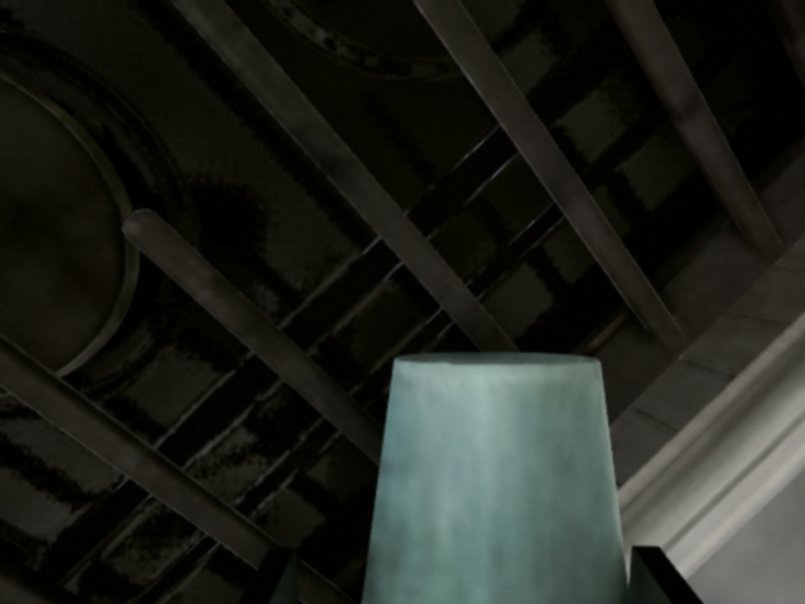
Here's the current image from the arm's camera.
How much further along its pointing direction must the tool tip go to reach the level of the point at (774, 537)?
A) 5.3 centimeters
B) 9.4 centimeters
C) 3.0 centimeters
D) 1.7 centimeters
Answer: A
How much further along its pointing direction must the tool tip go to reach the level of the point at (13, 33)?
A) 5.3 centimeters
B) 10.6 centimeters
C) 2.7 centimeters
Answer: A
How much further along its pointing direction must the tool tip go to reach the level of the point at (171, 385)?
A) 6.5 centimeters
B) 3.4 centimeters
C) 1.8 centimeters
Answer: A
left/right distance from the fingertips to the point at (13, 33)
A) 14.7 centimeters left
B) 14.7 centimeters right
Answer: A
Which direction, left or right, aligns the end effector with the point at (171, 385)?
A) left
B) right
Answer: A
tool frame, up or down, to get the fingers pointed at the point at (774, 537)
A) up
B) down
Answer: B
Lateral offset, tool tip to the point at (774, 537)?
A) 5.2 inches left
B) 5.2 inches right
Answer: B
